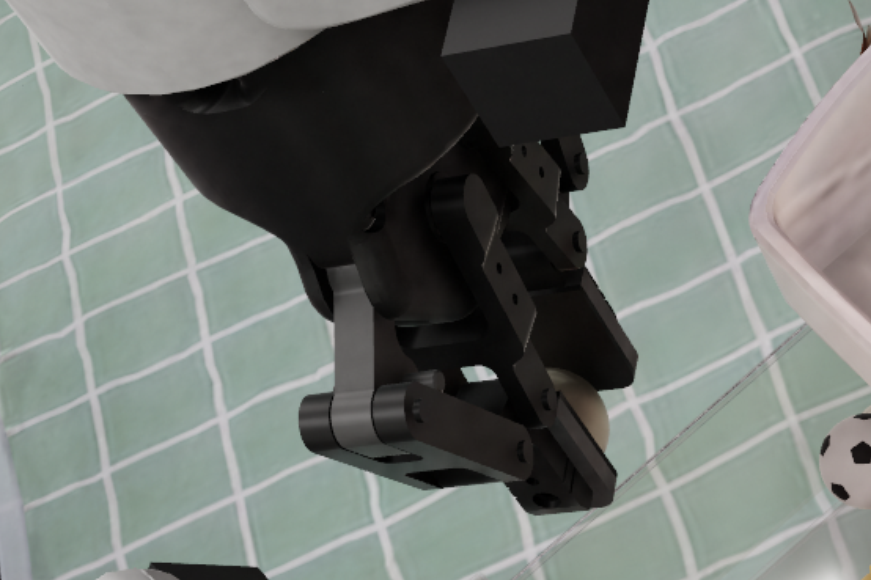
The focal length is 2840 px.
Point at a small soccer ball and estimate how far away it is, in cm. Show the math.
Position in the image: (867, 453)
Opposite edges: (867, 413), (867, 508)
Apparent span = 508 - 413 = 95 px
Physical span: about 2.4 cm
Distance = focal length * physical span / apparent span = 2840 * 2.4 / 95 = 71.7 cm
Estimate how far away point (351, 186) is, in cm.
54.8
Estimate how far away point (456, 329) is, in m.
0.609
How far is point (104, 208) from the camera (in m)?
1.117
